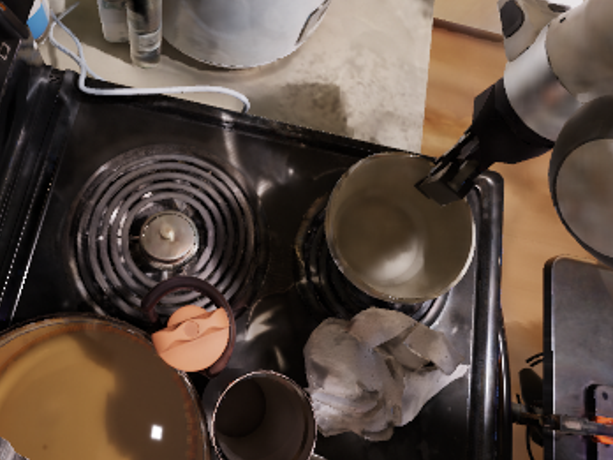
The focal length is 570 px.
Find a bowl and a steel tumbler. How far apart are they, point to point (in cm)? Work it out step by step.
Bowl: pixel (390, 217), depth ≈ 64.9 cm
Steel tumbler: pixel (273, 422), depth ≈ 53.1 cm
Difference in the image plane ≈ 22.8 cm
Depth difference = 64.9 - 53.1 = 11.8 cm
Straight-line distance = √(difference in the image plane² + depth difference²) = √(22.8² + 11.8²) = 25.7 cm
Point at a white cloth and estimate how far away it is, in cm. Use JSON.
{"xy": [346, 356], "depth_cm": 52.8}
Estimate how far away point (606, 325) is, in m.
0.70
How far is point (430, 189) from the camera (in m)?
0.53
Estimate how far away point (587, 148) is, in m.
0.29
